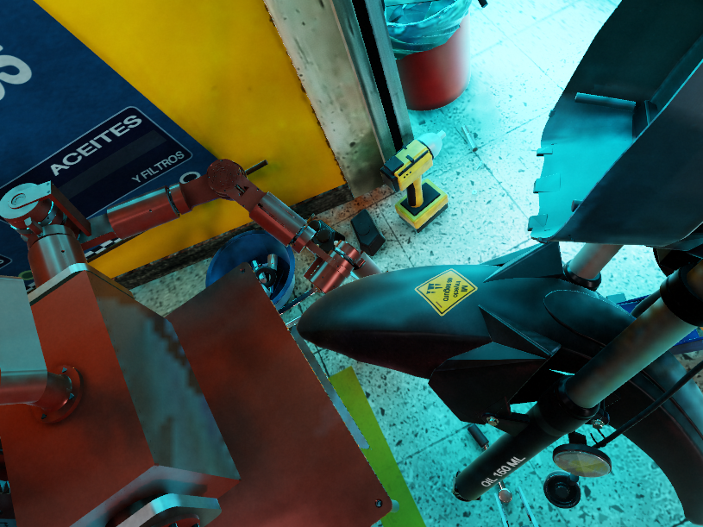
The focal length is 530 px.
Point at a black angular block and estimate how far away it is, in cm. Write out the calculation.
Location: (363, 232)
Opposite edges: (355, 215), (376, 251)
Span in pixels = √((376 - 355)² + (251 - 215)²) = 42 px
True span ≈ 11.3 cm
Distance = focal length · true span / span in pixels = 530 · 11.3 / 42 = 142.6 cm
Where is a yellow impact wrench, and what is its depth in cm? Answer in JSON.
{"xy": [424, 197], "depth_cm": 132.8}
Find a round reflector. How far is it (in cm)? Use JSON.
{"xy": [581, 454], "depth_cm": 53.4}
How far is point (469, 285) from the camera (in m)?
0.60
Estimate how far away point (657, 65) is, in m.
0.46
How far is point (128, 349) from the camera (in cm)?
69.9
